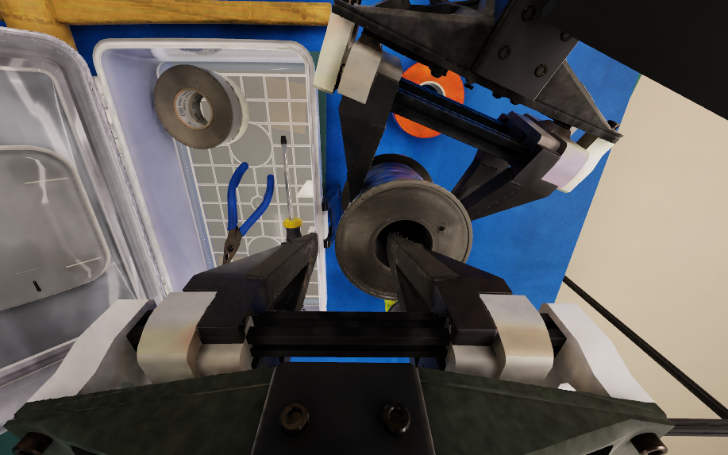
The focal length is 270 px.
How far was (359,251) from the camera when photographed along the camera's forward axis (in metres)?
0.160

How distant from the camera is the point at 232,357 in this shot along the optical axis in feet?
0.232

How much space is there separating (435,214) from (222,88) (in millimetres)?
230

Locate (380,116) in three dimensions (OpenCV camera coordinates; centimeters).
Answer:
(0.8, -5.3, 12.7)

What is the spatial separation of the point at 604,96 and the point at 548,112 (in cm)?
26.5

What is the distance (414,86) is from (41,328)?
0.442 m

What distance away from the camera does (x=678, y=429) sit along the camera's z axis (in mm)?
506

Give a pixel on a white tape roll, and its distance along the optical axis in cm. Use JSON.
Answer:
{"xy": [241, 132], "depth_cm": 28.6}

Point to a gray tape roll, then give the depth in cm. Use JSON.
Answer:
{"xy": [176, 117], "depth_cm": 25.4}

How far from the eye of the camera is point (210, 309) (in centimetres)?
7.5

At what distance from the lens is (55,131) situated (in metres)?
0.252

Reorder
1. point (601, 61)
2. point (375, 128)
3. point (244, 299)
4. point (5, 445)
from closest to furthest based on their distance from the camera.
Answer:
point (244, 299) → point (375, 128) → point (601, 61) → point (5, 445)

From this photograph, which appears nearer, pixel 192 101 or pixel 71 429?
pixel 71 429

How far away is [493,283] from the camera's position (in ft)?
0.289

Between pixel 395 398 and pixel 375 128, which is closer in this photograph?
pixel 395 398

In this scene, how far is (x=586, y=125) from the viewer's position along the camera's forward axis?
0.125 m

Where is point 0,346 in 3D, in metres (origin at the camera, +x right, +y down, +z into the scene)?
(-0.368, 0.120, 0.268)

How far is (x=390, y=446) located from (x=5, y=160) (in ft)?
1.243

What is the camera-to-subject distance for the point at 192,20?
24.4 centimetres

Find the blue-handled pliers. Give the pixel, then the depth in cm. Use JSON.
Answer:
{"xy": [232, 223], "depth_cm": 33.1}
